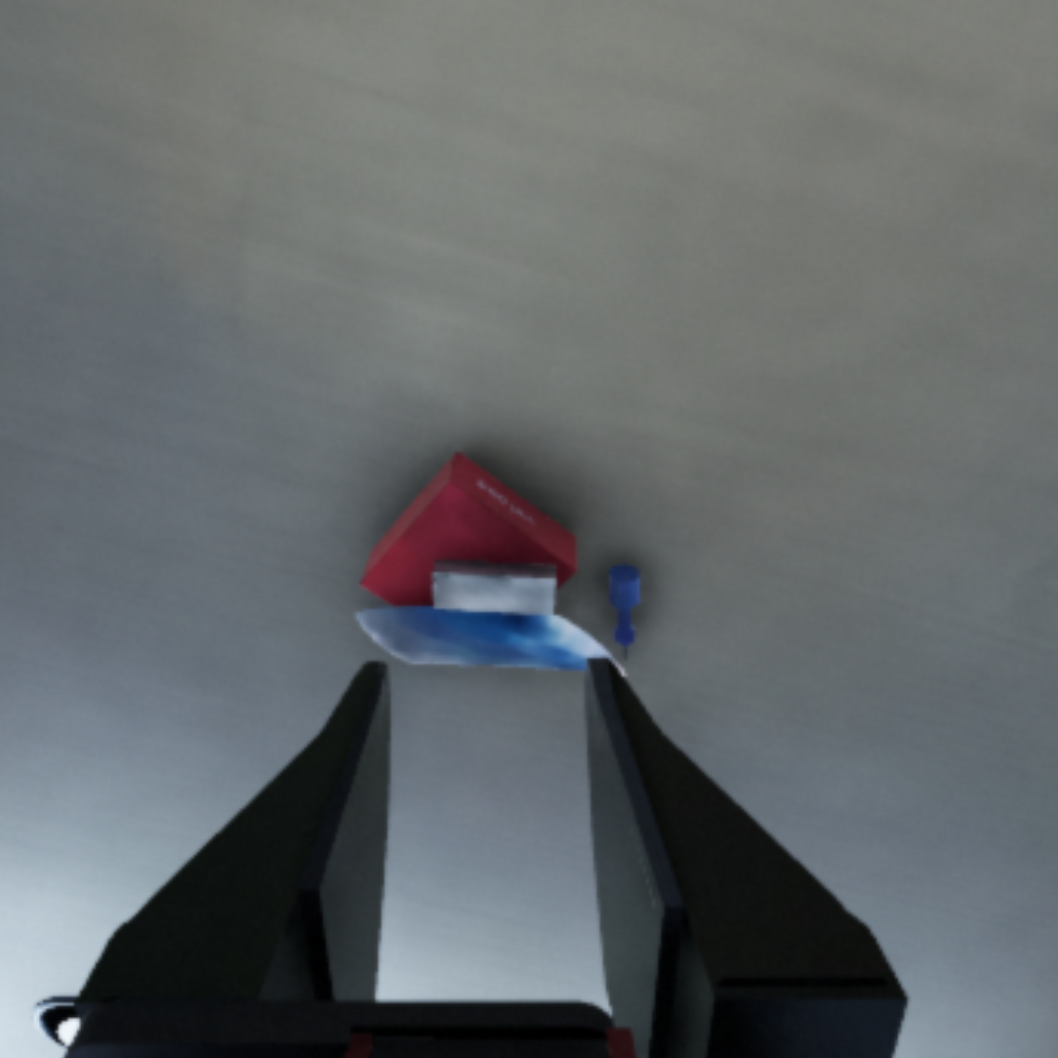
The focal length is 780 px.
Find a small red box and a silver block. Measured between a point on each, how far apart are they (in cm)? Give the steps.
Small red box: pixel (478, 527), depth ≈ 19.0 cm
Silver block: pixel (527, 588), depth ≈ 19.1 cm
Gap in the image plane ≈ 1.9 cm
Depth gap = 19.1 - 19.0 = 0.1 cm
Total distance = √(gap in the image plane² + depth gap²) = √(1.9² + 0.1²) = 1.9 cm
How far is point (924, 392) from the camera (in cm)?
18.0
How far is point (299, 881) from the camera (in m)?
0.105
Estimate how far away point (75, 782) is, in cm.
28.6
